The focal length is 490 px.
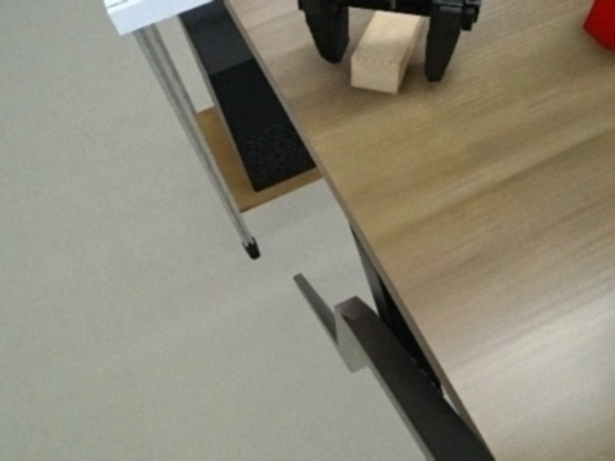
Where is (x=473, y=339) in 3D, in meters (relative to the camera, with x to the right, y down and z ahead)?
(0.073, 0.048, 0.214)

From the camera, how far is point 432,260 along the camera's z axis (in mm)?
235

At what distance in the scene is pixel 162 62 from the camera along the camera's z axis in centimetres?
58.0

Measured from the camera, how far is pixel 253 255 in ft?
3.360

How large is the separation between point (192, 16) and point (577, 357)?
27.94 inches

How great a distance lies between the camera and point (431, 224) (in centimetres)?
24.4

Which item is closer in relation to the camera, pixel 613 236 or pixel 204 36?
pixel 613 236

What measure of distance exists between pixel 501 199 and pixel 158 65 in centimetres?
47.7

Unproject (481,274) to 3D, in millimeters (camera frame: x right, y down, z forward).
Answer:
(81, 21, 228)

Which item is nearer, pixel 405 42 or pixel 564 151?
pixel 564 151

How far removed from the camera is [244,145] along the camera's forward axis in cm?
81.0

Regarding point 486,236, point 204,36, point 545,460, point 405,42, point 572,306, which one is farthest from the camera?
point 204,36

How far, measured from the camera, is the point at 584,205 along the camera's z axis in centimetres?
23.8

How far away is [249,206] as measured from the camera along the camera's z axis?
3.028 feet

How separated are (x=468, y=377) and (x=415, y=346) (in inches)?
3.63

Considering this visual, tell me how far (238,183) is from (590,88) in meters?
0.738

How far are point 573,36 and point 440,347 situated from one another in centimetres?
21.2

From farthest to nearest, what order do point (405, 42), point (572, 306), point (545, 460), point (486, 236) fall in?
point (405, 42) > point (486, 236) > point (572, 306) > point (545, 460)

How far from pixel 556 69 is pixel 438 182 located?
4.15 inches

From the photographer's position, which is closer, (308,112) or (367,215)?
(367,215)

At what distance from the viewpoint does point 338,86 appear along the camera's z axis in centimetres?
29.6

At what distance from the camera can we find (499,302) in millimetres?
221

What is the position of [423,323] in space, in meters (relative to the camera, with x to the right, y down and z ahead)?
(0.053, 0.042, 0.221)
